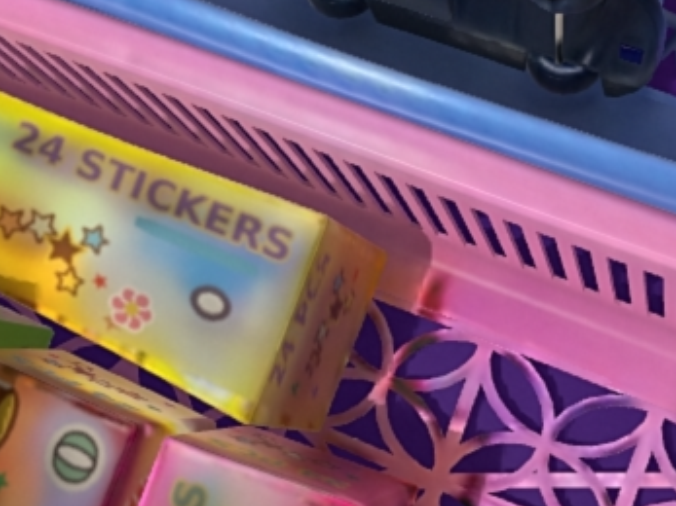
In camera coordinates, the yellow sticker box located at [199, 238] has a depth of 0.213m.
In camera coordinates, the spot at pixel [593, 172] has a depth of 0.192m.
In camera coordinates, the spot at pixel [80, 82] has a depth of 0.233m.
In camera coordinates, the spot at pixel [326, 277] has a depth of 0.216m.
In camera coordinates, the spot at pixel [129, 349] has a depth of 0.214m.
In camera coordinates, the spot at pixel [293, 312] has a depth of 0.209m.
